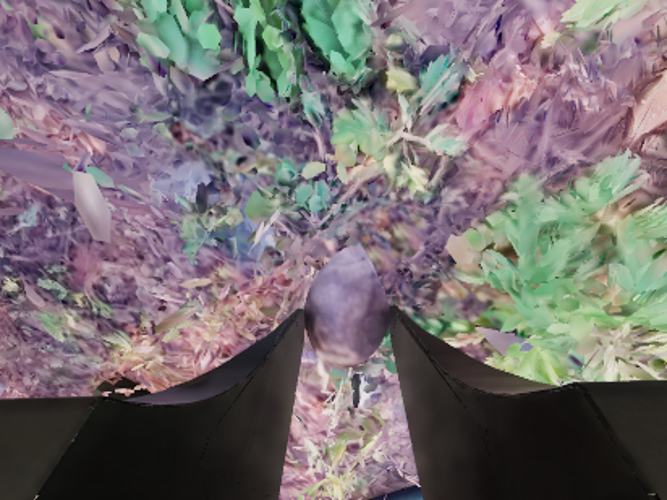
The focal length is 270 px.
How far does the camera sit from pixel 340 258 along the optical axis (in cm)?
12.9

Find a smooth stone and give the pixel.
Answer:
[348,300]

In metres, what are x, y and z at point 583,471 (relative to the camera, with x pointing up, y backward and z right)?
(-0.024, -0.029, 0.027)

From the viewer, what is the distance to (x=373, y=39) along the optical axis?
0.483ft

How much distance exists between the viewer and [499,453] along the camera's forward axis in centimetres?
4.5

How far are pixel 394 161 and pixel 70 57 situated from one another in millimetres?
232

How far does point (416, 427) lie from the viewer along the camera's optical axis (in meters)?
0.10

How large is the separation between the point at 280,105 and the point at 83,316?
0.30 metres

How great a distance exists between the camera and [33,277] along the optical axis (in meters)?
0.28

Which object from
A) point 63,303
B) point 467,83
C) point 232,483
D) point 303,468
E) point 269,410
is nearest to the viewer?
point 232,483

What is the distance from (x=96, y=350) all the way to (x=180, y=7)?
357 millimetres

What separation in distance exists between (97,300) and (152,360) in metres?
0.08

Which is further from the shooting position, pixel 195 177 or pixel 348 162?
pixel 195 177

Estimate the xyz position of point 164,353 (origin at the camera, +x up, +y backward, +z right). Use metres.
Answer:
(-0.106, -0.302, -0.173)

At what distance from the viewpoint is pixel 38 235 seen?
0.25 meters

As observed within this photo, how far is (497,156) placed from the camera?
0.522 feet

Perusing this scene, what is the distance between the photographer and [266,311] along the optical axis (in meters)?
0.23

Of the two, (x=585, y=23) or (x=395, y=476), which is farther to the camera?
(x=395, y=476)
